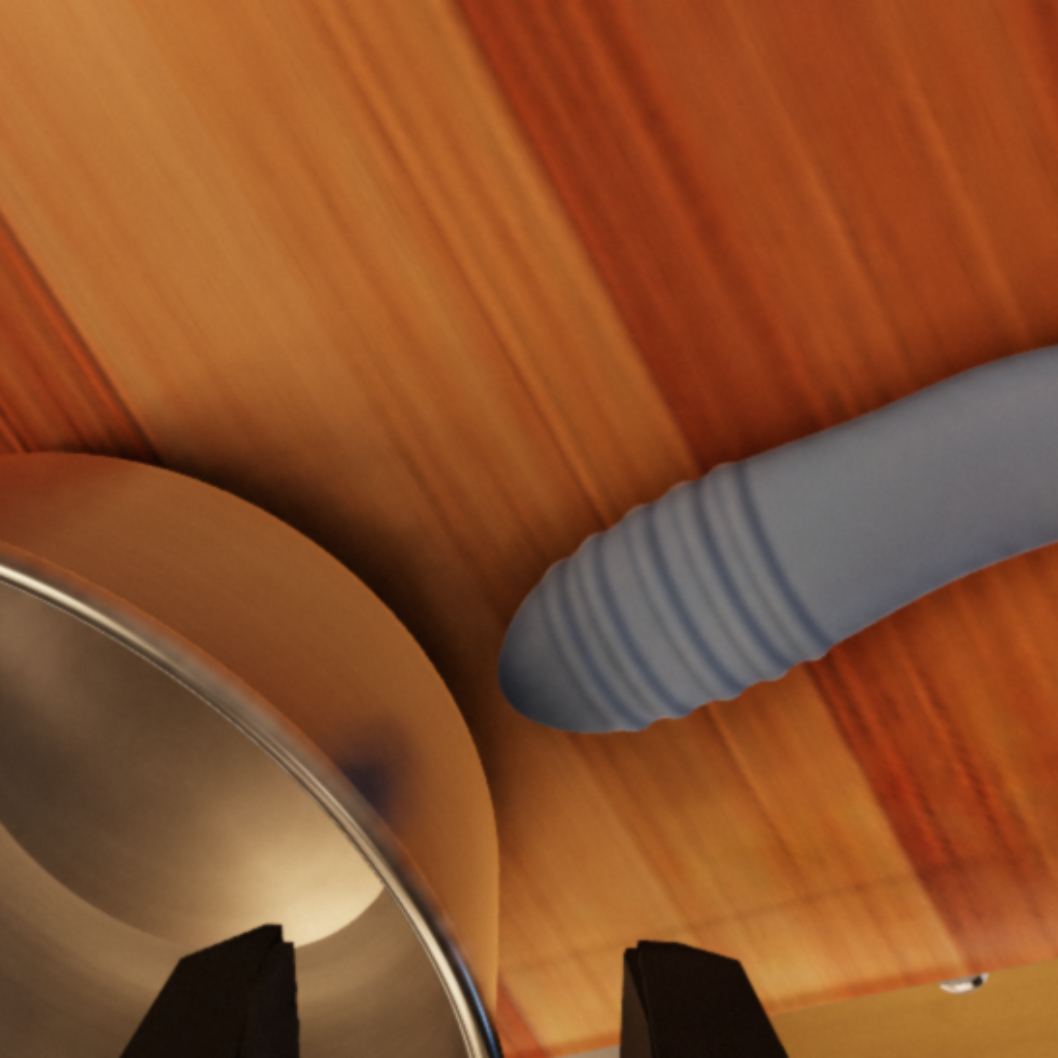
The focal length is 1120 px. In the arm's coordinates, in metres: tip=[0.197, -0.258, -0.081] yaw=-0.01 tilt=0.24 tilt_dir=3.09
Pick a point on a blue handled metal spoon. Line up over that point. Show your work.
Blue handled metal spoon: pixel (854, 547)
Spot straight below the gripper: (481, 980)
Offset right in the picture ≈ 0.033 m
Offset up in the picture ≈ 0.050 m
Picture right, in the arm's axes = (cos(yaw), sin(yaw)) = (cos(-0.01), sin(-0.01)) = (1.000, -0.010)
Picture up, in the arm's axes = (-sin(yaw), cos(yaw)) = (0.010, 1.000)
Move = offset right × picture right + offset up × picture up = 0.033 × (1.000, -0.010) + 0.050 × (0.010, 1.000) = (0.034, 0.050) m
New position = tip + move = (0.197, -0.258) + (0.034, 0.050) = (0.231, -0.208) m
Length of the move = √(0.034² + 0.050²) = 0.060 m
Lined up before moving (within 0.02 m)? 0.060 ≥ 0.02, so no
